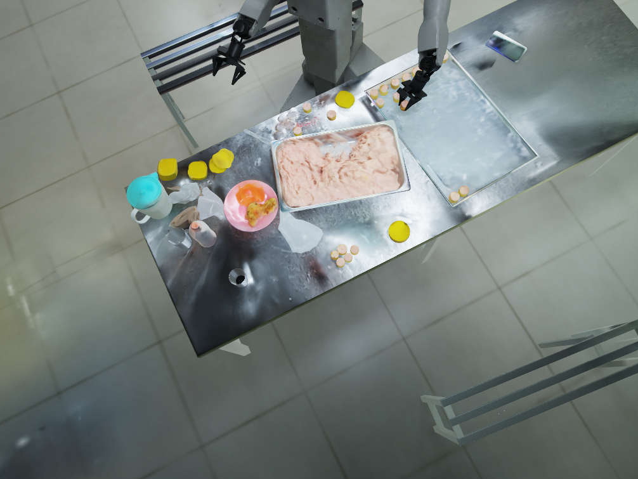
Query: From where this photo was taken, how far away is the translucent plastic bag near (211, 202)?
Result: 2.01 meters.
Query: 0.8 meters: is the fried fritter near (259, 209) farther than that from the camera? Reply YES or NO.
Result: YES.
Query: Check whether the distance from the camera to the jug turquoise lid near (141, 191) is below 0.8 meters. Reply YES or NO.
Result: NO.
Query: Does the camera see the surface at (163, 44) from a shorter distance than the translucent bottle near (205, 241)? Reply YES or NO.
Result: NO.
Query: Can you tell how far the slatted bench near (214, 39) is from the camera?
Result: 2.56 meters.
